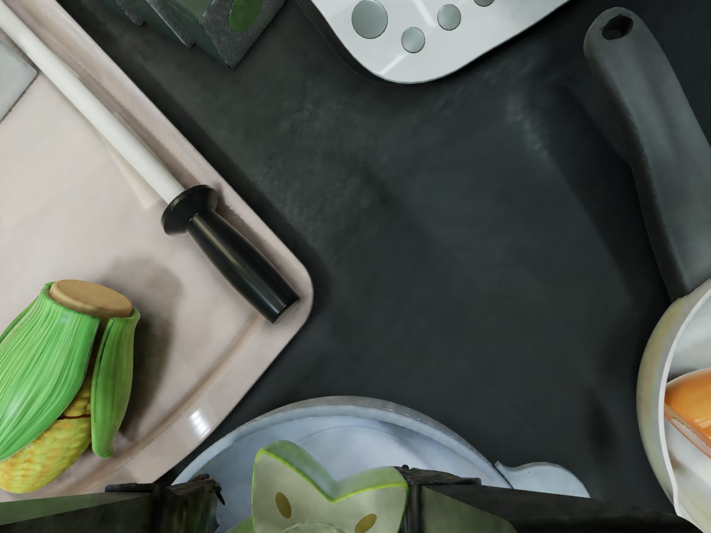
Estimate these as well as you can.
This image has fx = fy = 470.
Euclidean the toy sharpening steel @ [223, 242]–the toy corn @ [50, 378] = 2.7 inches
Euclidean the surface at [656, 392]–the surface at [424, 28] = 5.6 inches
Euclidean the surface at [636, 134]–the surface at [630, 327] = 2.9 inches
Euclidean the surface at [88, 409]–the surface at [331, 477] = 3.9 inches
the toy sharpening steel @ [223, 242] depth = 6.5 inches
